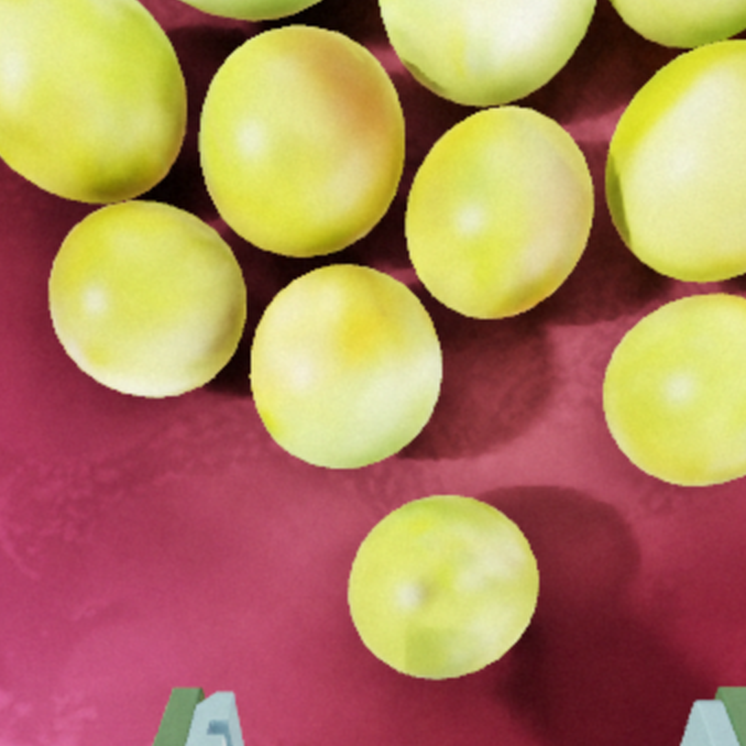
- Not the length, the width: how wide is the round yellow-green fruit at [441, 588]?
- 3.1 centimetres
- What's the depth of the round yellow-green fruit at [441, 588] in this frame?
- 12.4 centimetres
